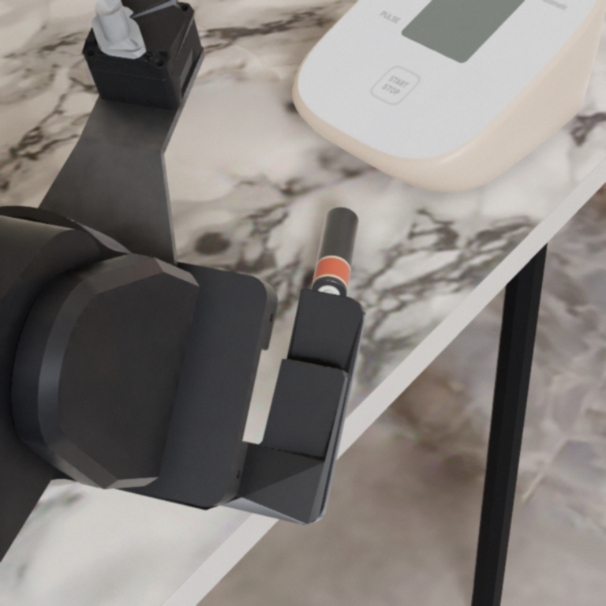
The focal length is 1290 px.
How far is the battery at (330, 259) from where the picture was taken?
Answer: Approx. 50.6 centimetres.
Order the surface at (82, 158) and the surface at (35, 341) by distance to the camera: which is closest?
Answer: The surface at (35, 341).
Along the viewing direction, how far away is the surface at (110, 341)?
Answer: Approx. 28.8 centimetres.
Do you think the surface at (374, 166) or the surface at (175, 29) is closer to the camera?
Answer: The surface at (175, 29).
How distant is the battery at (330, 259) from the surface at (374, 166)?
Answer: Approx. 8.5 centimetres.
